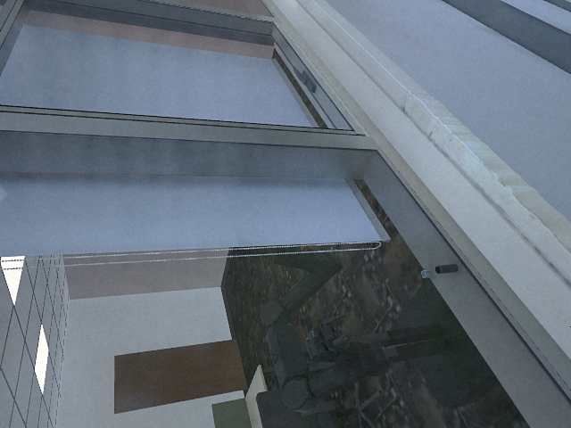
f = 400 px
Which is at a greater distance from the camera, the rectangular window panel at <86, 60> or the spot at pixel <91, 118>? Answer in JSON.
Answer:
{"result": "rectangular window panel at <86, 60>"}
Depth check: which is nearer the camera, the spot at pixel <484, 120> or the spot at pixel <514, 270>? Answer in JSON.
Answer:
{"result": "spot at pixel <514, 270>"}
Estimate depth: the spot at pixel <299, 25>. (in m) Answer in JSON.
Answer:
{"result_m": 2.28}
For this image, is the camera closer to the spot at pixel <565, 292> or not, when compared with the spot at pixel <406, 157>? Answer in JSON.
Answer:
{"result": true}
